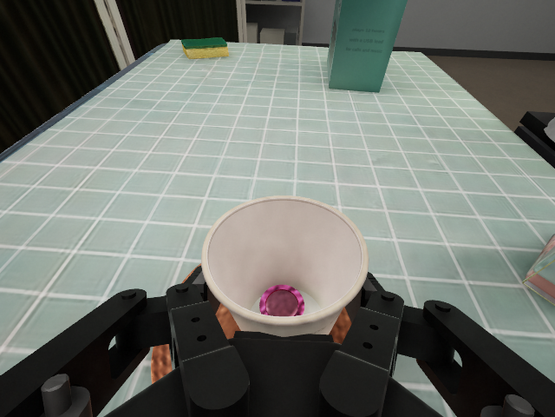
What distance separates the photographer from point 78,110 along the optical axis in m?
0.412

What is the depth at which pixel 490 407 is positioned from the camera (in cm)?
6.5

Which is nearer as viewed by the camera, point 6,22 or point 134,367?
point 134,367

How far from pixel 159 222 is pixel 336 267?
185mm

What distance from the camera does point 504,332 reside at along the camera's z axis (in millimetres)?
187

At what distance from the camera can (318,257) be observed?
155 mm

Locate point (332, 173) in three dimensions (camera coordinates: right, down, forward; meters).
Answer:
(0.067, -0.043, 0.314)

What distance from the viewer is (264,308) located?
0.167 m

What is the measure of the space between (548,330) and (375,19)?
1.503ft

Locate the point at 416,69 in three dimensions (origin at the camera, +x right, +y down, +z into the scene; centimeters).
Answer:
(32.2, -32.0, 59.6)

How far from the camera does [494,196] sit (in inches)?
11.48

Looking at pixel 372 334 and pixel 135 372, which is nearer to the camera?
pixel 372 334

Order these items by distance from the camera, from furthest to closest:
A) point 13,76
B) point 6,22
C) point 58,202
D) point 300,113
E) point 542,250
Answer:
1. point 13,76
2. point 6,22
3. point 300,113
4. point 58,202
5. point 542,250

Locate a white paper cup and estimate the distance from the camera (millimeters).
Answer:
(247, 254), 154 millimeters

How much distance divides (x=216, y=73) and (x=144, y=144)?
286 millimetres

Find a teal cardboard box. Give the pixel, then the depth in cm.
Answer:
(361, 53), 45.2 cm

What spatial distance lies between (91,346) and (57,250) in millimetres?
208

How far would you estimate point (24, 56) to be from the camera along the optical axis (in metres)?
0.694

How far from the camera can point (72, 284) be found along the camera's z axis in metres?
0.205
